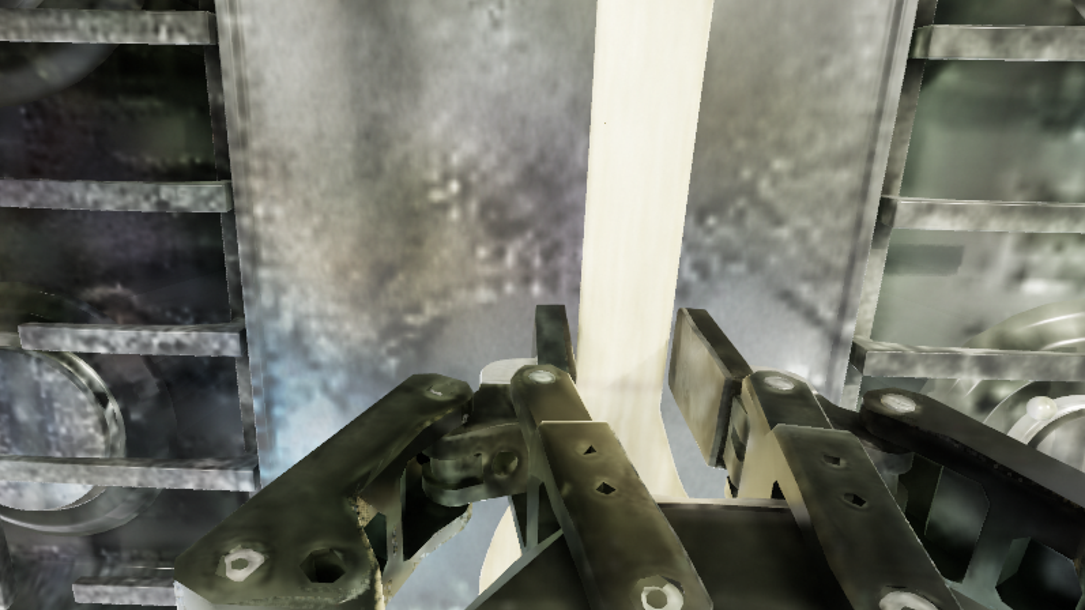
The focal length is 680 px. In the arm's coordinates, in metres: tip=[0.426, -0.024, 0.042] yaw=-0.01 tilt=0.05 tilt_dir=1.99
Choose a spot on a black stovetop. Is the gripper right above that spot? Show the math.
Black stovetop: at (119, 25)
Spot straight below the gripper: (582, 256)
Gap right in the picture ≈ -0.161 m
Gap up in the picture ≈ 0.074 m
Picture right, in the arm's axes = (cos(yaw), sin(yaw)) = (cos(-0.01), sin(-0.01)) = (1.000, -0.010)
Picture up, in the arm's axes = (-sin(yaw), cos(yaw)) = (0.010, 1.000)
Move = gap right * picture right + gap up * picture up = -0.161 * (1.000, -0.010) + 0.074 * (0.010, 1.000) = (-0.160, 0.076) m
New position = tip + move = (0.426, -0.024) + (-0.160, 0.076) = (0.266, 0.052) m
Length of the move = sqrt((-0.160)^2 + 0.076^2) = 0.177 m
Lined up (within 0.02 m)? 0.177 >= 0.02, so no
